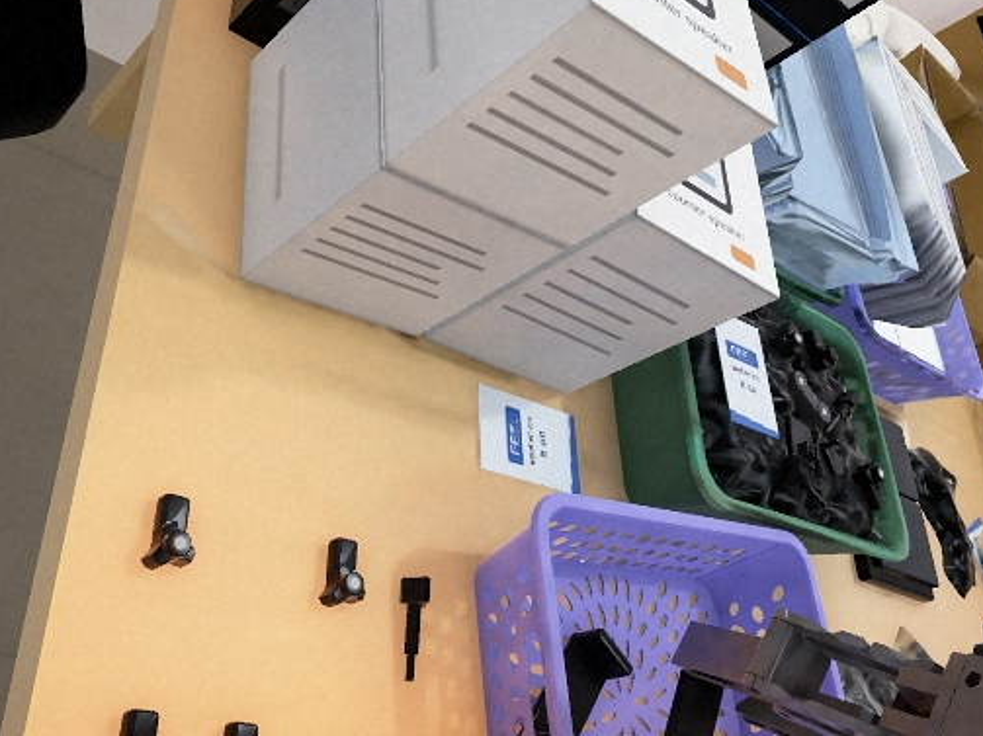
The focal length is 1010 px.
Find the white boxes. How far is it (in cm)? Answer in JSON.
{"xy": [382, 237], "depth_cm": 45.3}
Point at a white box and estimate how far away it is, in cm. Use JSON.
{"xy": [638, 82], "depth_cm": 36.7}
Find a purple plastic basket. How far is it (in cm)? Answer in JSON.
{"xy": [534, 578], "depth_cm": 46.2}
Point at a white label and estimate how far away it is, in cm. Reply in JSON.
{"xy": [743, 348], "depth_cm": 64.6}
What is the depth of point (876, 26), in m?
1.17
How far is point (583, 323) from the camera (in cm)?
53.3
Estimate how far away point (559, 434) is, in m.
0.59
